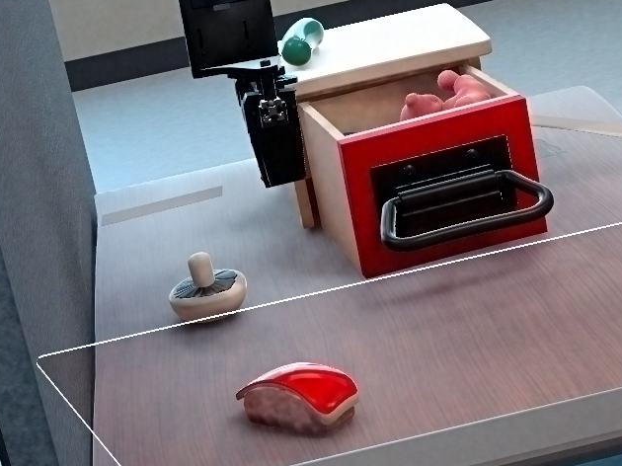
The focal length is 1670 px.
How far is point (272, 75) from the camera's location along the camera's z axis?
2.767ft

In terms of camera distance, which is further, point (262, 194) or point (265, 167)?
point (262, 194)

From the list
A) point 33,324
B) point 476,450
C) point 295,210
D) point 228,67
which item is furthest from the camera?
point 295,210

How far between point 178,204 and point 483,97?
30.2cm

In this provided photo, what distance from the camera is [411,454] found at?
0.573 metres

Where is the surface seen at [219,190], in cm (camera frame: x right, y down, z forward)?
(-6.8, -3.2, 124.1)

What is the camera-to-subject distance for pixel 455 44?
1077 millimetres

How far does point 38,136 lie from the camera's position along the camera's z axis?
0.974m

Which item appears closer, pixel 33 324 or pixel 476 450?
pixel 476 450

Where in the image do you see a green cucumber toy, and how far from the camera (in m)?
(293,42), 1.094 m

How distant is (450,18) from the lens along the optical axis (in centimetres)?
115.7

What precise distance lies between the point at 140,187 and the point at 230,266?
247 mm

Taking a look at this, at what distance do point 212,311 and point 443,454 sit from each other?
405mm

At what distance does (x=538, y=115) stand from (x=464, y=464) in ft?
2.406

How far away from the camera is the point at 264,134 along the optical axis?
0.855 metres

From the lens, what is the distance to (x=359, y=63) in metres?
1.079

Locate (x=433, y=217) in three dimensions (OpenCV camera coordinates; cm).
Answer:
(7.2, -0.9, 97.8)

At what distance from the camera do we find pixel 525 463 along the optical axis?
560 millimetres

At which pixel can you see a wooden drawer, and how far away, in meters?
(369, 210), 0.981 meters
